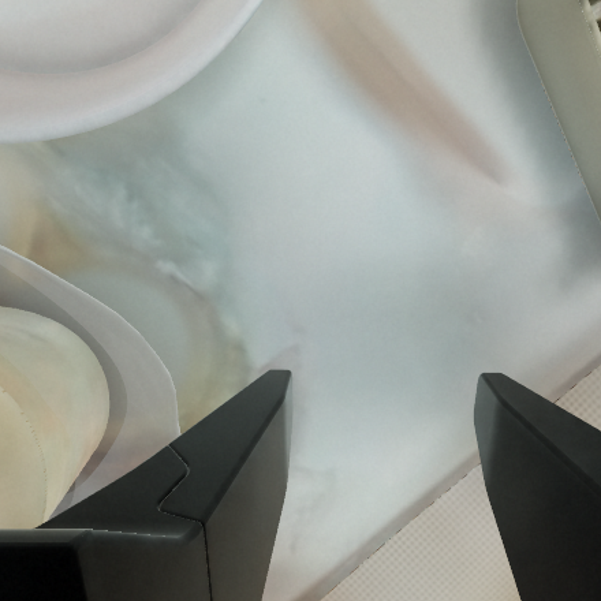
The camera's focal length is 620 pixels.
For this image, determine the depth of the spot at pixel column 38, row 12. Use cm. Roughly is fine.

17 centimeters.

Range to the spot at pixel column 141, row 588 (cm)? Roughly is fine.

5 centimeters.

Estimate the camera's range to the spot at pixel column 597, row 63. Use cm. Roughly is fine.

16 centimeters.

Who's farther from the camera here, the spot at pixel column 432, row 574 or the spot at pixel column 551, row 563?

The spot at pixel column 432, row 574.

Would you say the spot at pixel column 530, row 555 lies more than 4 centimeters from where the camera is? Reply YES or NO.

YES.

